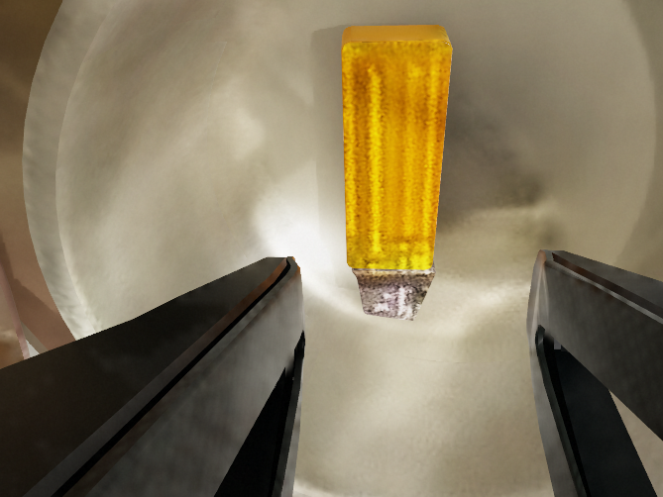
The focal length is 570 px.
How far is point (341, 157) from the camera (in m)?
0.151
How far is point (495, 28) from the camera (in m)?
0.129
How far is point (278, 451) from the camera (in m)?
0.069
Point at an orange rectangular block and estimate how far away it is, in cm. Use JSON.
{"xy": [404, 180], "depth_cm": 14.0}
